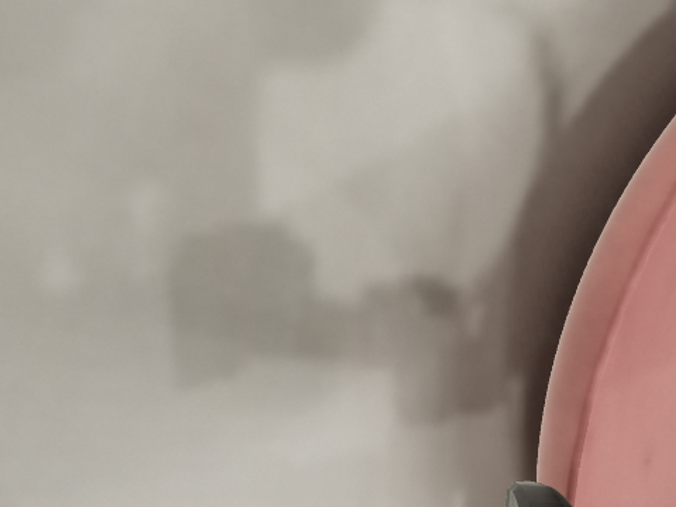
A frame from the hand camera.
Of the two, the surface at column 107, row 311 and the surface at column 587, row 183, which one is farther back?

The surface at column 587, row 183.

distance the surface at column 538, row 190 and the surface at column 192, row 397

About 7.4 centimeters.

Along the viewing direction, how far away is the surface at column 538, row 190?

About 14.5 centimeters.

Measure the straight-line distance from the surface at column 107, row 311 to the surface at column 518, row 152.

About 7.8 centimeters.

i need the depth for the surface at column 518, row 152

About 14.1 centimeters.

